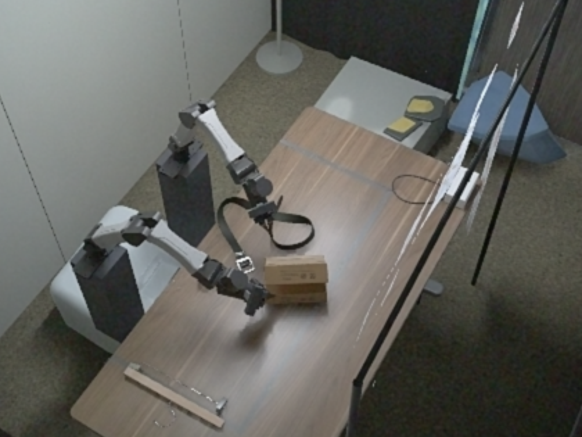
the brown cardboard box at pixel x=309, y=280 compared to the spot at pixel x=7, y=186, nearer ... the brown cardboard box at pixel x=309, y=280
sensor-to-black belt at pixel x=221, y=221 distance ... 2.87 metres
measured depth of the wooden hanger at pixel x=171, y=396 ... 2.49 metres
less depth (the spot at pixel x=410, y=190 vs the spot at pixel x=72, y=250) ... the spot at pixel x=410, y=190
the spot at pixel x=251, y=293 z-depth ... 2.46 metres
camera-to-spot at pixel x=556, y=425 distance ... 3.36 metres
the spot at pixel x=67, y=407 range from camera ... 3.38 metres
